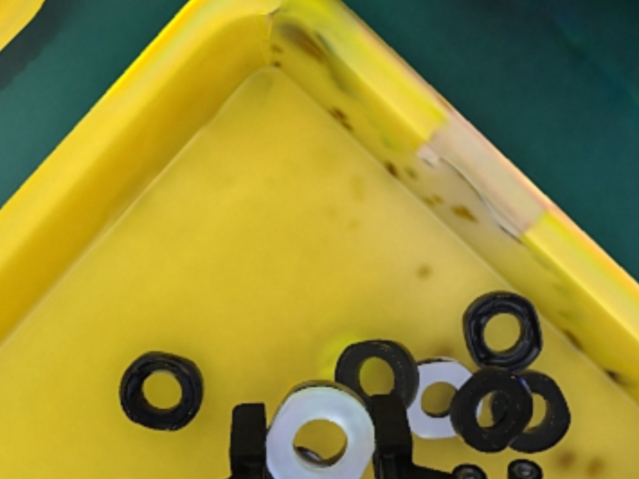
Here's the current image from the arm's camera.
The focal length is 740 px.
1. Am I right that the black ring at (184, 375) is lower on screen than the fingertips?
no
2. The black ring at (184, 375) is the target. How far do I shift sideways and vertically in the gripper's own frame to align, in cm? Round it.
4 centimeters left, then 2 centimeters down
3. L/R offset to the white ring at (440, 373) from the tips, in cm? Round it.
4 centimeters right
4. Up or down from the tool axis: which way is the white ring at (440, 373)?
down
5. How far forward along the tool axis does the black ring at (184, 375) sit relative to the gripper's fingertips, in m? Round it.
about 0.05 meters
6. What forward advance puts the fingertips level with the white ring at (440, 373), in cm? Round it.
about 5 centimeters
